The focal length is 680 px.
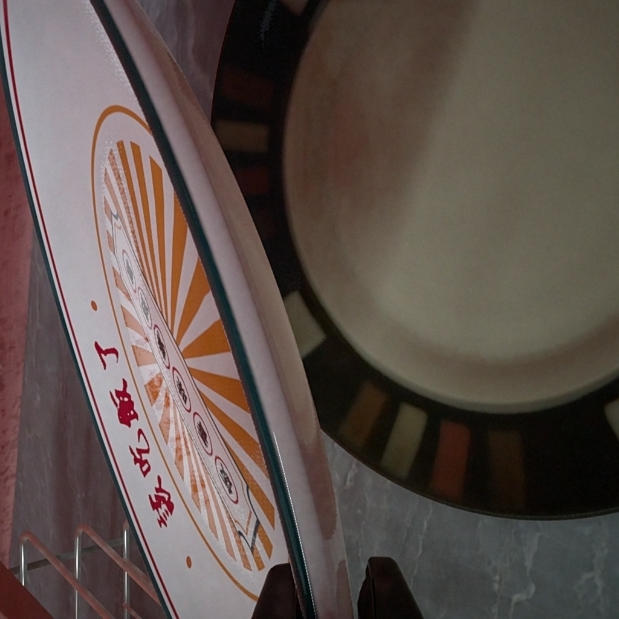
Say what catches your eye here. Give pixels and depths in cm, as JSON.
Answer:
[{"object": "wire dish rack", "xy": [10, 586], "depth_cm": 30.0}, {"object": "white plate", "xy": [194, 463], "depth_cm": 16.9}]

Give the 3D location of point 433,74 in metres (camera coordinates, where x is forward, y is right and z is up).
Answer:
(0.229, 0.042, 0.079)

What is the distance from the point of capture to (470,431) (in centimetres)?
22.5

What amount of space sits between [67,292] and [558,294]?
154 mm

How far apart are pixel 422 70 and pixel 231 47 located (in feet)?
0.259

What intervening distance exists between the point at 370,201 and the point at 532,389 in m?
0.091

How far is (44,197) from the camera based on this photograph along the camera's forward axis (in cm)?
20.1

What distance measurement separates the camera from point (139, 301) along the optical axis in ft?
0.557

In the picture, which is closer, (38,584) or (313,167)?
(313,167)

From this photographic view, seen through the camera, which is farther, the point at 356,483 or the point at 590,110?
the point at 356,483

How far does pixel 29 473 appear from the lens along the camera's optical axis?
53.2cm

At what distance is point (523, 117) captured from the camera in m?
0.209

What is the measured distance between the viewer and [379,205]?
25.2 centimetres

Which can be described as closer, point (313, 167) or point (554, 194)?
point (554, 194)

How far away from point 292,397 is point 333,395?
195 mm

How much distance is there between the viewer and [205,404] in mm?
139

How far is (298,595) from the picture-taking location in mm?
68

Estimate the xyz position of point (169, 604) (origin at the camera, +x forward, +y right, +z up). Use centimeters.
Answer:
(19.4, -4.0, -8.4)
